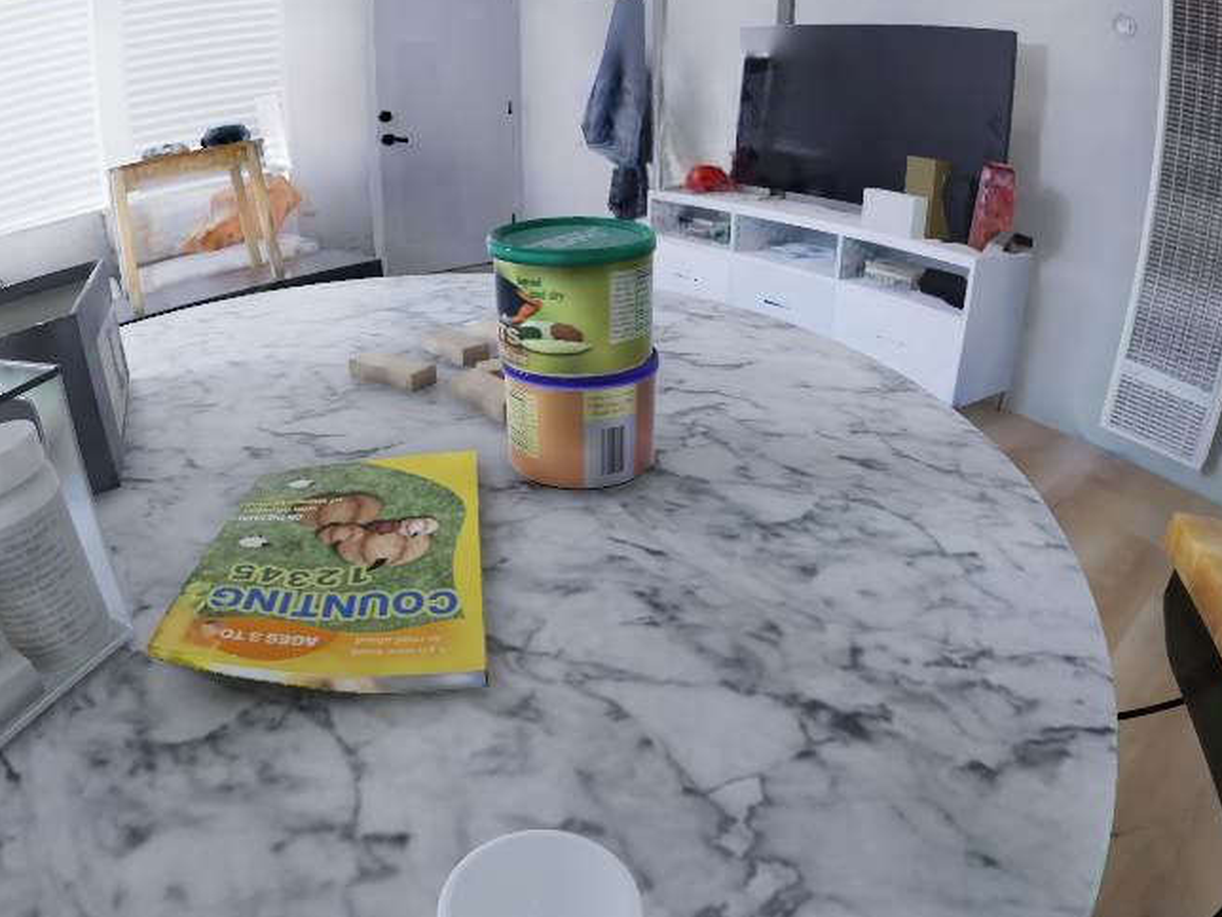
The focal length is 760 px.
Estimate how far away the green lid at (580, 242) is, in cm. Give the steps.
True span ≈ 8.3 cm
Edge pixels: (488, 242), (656, 242)
Span in the image = 656 − 488 = 168 px
Distance from the camera = focal length × true span / span in the image = 760 × 8.3 / 168 = 37.5 cm
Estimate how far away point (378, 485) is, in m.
0.394
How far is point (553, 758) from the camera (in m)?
0.247
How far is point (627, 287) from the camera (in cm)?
35.6
